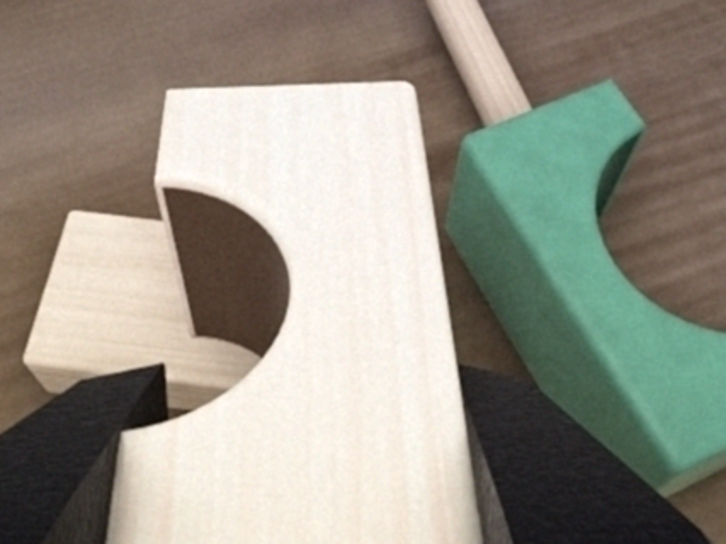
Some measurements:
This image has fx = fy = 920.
**camera to pixel (80,36) distance pls
(Unit: m)**
0.188 m

**From this vantage point, how far off is the green arch block seen at (703,413) in m?**
0.123 m

**Next: depth of pixel (38,402) minus depth of the natural wooden arch block seen at (347,325). (Unit: m)**
0.070 m

**From this vantage point, how far off is pixel (124,332) in m?**
0.142 m

**i need the depth for pixel (335,466)
(Unit: m)**
0.072 m

